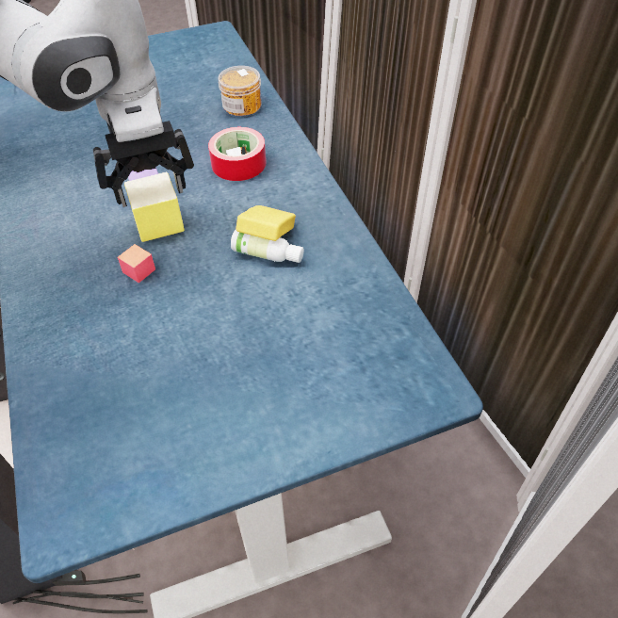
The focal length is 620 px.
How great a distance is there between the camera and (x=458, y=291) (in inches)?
55.73

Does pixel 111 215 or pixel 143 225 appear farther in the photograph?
pixel 111 215

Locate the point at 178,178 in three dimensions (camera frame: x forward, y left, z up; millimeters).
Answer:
(977, 208, 207)

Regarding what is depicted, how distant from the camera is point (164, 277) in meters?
0.960

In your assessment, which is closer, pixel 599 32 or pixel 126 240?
pixel 599 32

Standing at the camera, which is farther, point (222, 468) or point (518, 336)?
point (518, 336)

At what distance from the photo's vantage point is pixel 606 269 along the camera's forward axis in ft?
3.271

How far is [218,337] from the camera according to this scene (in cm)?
88.4

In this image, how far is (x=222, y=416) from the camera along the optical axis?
0.801 metres

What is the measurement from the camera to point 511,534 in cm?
131.1

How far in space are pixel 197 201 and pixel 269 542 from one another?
0.649 meters

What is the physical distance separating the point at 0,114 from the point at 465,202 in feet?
3.192

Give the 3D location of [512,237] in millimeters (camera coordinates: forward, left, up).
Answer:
(1171, -382, 133)

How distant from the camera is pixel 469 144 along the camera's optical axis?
1182mm

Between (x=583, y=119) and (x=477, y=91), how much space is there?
235mm

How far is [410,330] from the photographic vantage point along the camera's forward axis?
2.917ft

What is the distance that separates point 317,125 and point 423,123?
65.5cm

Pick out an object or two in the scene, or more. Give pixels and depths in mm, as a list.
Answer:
- yellow sponge (269, 228): 937 mm
- red tape roll (229, 140): 1141 mm
- yellow cube (165, 211): 981 mm
